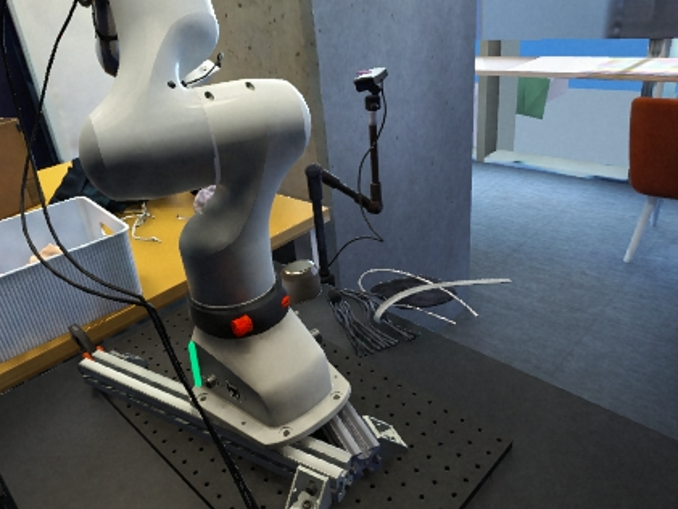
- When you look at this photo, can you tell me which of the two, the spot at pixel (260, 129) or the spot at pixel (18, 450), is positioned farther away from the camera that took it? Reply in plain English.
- Looks like the spot at pixel (18, 450).
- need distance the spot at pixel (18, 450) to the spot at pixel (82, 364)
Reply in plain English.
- Looks like 13.7 cm.
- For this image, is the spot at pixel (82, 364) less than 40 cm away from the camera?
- no
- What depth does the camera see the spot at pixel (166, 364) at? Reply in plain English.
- 84.0 cm or so.
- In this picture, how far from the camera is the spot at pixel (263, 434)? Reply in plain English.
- Somewhere near 61.8 cm.
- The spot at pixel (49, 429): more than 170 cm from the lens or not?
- no
